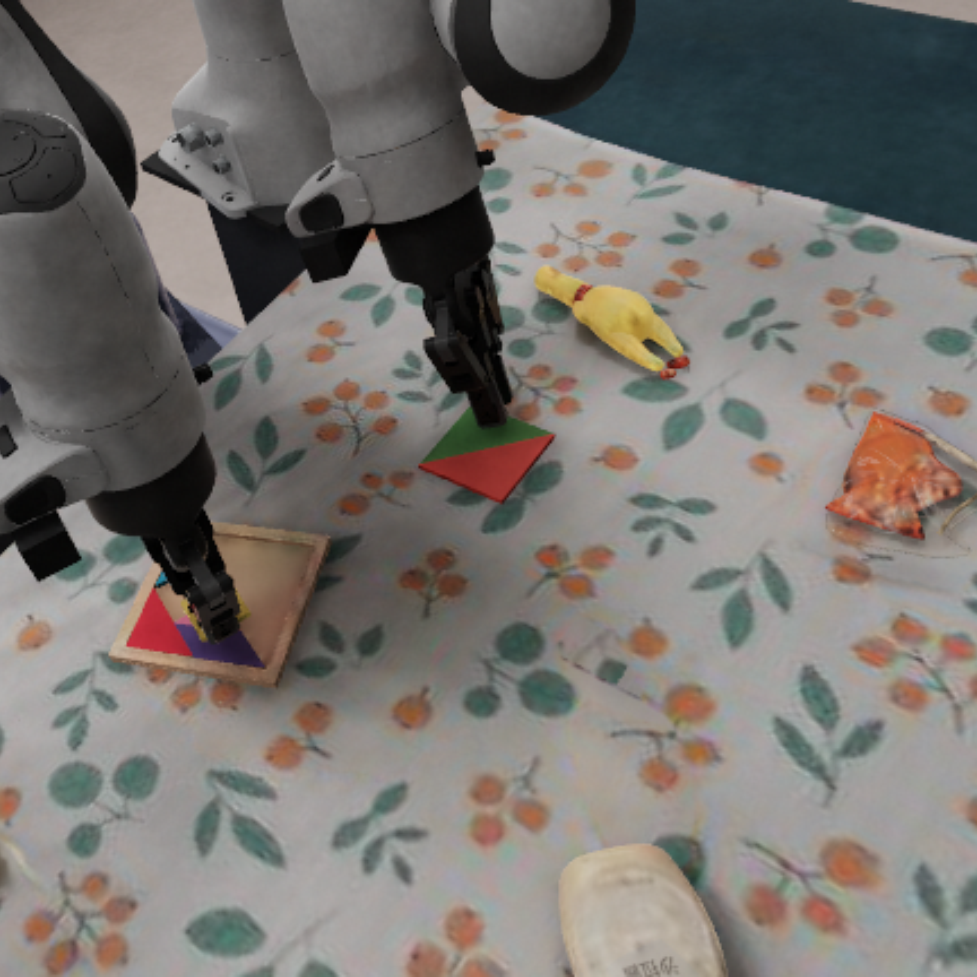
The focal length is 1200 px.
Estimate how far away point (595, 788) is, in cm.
68.4
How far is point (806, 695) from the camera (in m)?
0.70
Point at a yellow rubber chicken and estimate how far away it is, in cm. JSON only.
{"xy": [600, 308], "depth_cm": 90.2}
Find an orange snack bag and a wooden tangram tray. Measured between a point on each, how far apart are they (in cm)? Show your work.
Orange snack bag: at (896, 500), depth ~ 76.1 cm
Wooden tangram tray: at (288, 577), depth ~ 81.9 cm
Gap across the image ~ 39.3 cm
Depth gap = 81.9 - 76.1 = 5.8 cm
Total distance = sqrt(gap across the image**2 + depth gap**2) = sqrt(39.3**2 + 5.8**2) = 39.7 cm
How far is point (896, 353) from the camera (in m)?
0.86
